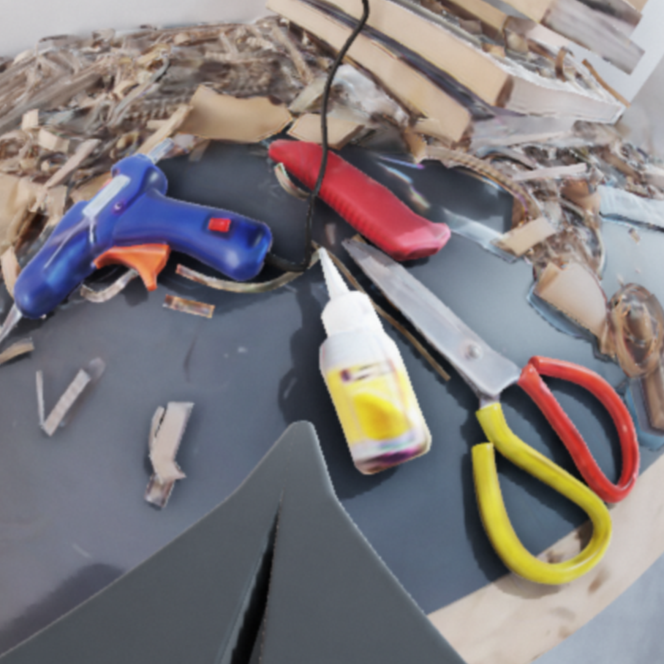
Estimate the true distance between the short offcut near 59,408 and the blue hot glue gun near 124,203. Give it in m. About 0.103 m apart.
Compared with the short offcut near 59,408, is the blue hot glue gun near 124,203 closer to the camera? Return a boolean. false
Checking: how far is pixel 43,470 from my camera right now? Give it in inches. Around 5.0 in.
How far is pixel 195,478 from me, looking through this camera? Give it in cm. It's roughly 14.4 cm from the lens.
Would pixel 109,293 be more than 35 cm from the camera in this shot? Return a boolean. false
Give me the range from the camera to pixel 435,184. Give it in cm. Estimated at 25.4 cm.
